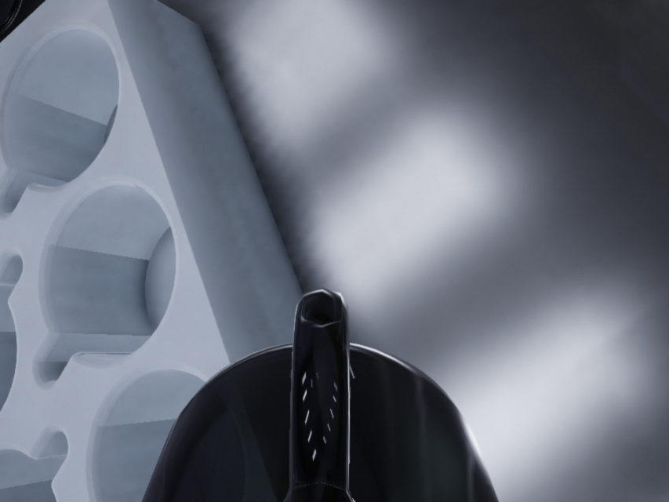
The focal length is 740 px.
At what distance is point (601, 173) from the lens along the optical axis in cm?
22.2

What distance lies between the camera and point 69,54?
27.7cm

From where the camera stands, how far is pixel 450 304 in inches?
9.42

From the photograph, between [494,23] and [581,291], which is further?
[494,23]

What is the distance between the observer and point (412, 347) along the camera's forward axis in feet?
0.80

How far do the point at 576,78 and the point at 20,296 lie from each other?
0.20m

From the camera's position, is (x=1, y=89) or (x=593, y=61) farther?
(x=1, y=89)

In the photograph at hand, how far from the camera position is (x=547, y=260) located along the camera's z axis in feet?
0.74

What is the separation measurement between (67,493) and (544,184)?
0.580 ft

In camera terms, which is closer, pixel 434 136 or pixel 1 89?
pixel 434 136

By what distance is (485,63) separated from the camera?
0.24 meters

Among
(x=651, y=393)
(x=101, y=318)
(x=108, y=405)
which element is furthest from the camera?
(x=101, y=318)

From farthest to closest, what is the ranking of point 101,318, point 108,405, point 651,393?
point 101,318 > point 108,405 > point 651,393

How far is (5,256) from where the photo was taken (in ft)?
0.85

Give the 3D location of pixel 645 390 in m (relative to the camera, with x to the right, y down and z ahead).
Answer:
(0.086, 0.039, 0.209)

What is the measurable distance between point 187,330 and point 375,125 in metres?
0.10

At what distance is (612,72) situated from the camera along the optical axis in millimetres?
224

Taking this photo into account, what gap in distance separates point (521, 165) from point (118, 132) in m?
0.13

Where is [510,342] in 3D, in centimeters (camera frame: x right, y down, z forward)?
(5.4, 2.8, 22.9)

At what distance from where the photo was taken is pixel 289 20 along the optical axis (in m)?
0.28

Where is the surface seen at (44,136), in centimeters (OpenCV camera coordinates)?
(-11.3, -4.5, 28.5)

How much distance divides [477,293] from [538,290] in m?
0.02

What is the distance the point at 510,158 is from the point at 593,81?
3.3cm
